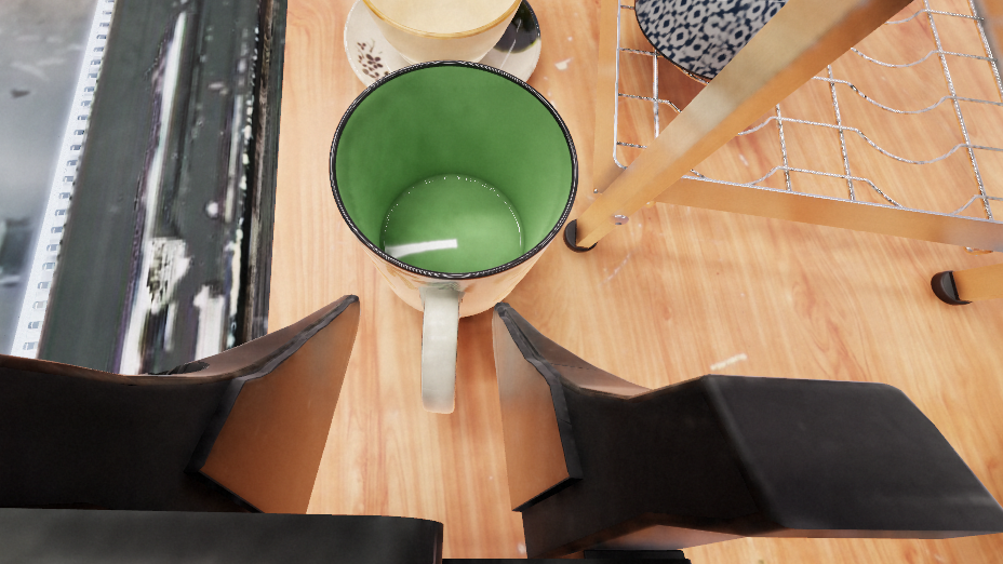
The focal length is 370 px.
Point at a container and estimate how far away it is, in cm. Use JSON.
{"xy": [471, 176], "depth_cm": 25.8}
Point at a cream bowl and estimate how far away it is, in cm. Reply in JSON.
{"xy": [464, 3], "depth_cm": 29.2}
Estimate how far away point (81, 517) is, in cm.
2.5
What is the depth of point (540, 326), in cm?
24.1
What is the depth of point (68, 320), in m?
0.230
